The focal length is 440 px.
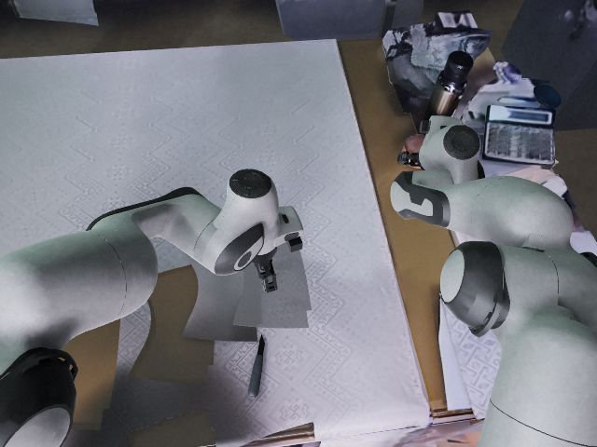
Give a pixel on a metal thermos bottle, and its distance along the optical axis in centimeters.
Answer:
(439, 102), 117.1 centimeters

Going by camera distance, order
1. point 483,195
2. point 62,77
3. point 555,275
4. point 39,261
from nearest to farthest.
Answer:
point 39,261 → point 555,275 → point 483,195 → point 62,77

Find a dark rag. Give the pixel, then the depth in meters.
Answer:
(406, 102), 1.321 meters

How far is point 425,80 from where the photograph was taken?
4.265 ft

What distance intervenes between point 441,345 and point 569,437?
1.791ft

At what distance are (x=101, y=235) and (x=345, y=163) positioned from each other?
0.82 meters

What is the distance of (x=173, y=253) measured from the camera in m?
1.06

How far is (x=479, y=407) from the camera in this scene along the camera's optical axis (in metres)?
0.89

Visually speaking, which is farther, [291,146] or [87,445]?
[291,146]

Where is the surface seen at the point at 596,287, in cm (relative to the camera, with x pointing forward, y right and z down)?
(50.7, 34.4, 7.4)

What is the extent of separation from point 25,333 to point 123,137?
942 millimetres

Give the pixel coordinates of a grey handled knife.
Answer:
(253, 381)

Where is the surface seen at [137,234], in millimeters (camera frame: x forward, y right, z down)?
(541, -198, 13)

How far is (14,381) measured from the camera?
0.37m

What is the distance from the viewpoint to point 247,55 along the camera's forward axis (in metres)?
1.44

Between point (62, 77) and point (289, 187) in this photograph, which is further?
point (62, 77)

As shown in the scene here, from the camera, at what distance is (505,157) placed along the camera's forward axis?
1101mm

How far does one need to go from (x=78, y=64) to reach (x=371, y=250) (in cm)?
109.9

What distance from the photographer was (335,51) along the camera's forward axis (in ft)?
4.78

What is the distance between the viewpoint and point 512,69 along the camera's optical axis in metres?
1.26

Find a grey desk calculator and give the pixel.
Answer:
(530, 128)
